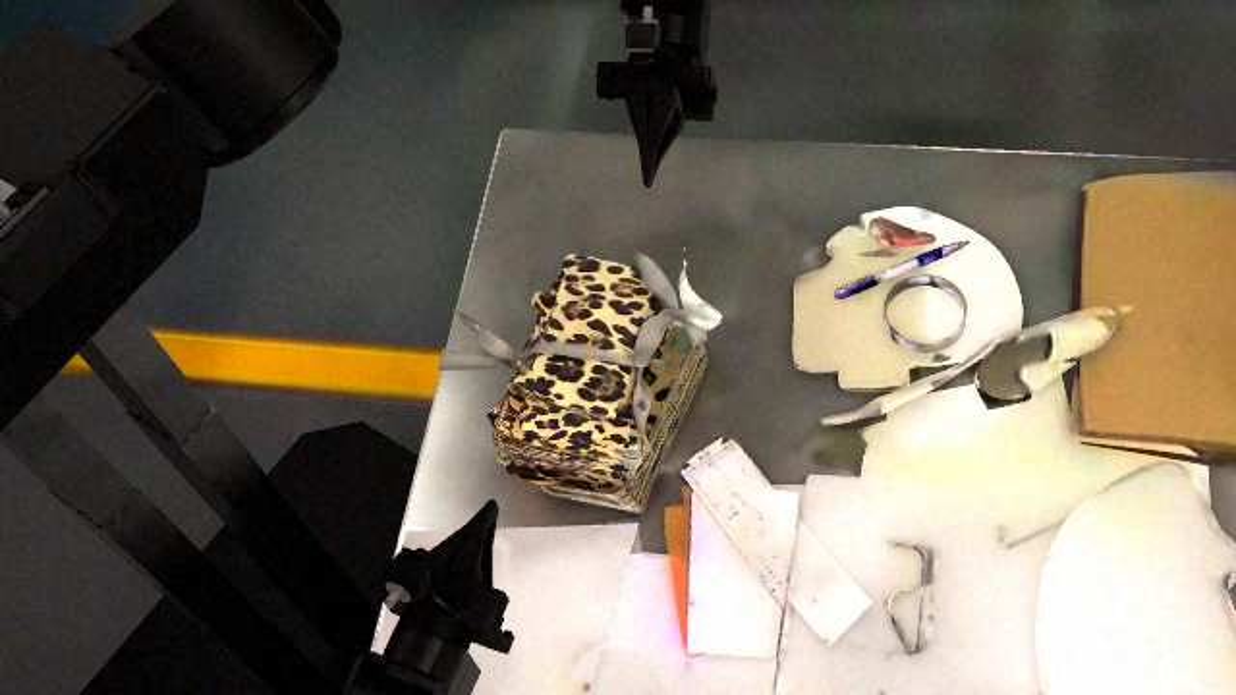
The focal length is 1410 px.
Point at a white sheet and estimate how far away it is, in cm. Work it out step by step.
Position in the image: (729, 558)
Endpoints: (732, 656), (743, 488)
Size in pixels = √((743 - 732)² + (656 - 488)²) = 168 px
Actual size ≈ 16.4 cm
Distance = focal length × actual size / size in pixels = 1410 × 16.4 / 168 = 137.6 cm
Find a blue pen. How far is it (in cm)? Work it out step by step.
Position in the image: (854, 290)
Endpoints: (834, 295), (969, 241)
Size in pixels = √((969 - 834)² + (295 - 241)²) = 145 px
Actual size ≈ 15.2 cm
Distance = focal length × actual size / size in pixels = 1410 × 15.2 / 145 = 147.8 cm
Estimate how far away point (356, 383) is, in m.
2.334
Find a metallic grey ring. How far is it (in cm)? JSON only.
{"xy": [937, 280], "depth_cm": 141.5}
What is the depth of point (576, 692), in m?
1.268
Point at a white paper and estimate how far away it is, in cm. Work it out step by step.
Position in the image: (844, 601)
Endpoints: (790, 601), (834, 561)
Size in pixels = √((834 - 790)² + (601 - 561)²) = 59 px
Actual size ≈ 5.6 cm
Distance = focal length × actual size / size in pixels = 1410 × 5.6 / 59 = 133.8 cm
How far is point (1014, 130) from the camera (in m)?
2.435
